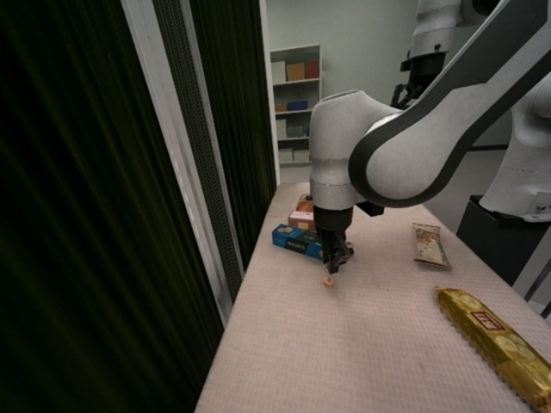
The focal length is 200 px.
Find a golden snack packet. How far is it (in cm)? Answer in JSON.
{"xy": [460, 305], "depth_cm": 36.4}
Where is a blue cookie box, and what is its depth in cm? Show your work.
Position in the image: (301, 241)
Edge pixels: (295, 251), (302, 229)
Size in pixels = sqrt((302 - 295)^2 + (251 - 229)^2) = 23 px
Actual size: about 7.1 cm
Distance from the camera = focal length * actual size / size in pixels = 200 * 7.1 / 23 = 61.7 cm
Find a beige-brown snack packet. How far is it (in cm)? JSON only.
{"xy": [436, 256], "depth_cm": 50.5}
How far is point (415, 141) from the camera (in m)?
0.19
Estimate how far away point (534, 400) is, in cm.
26.6
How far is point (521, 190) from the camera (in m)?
0.61
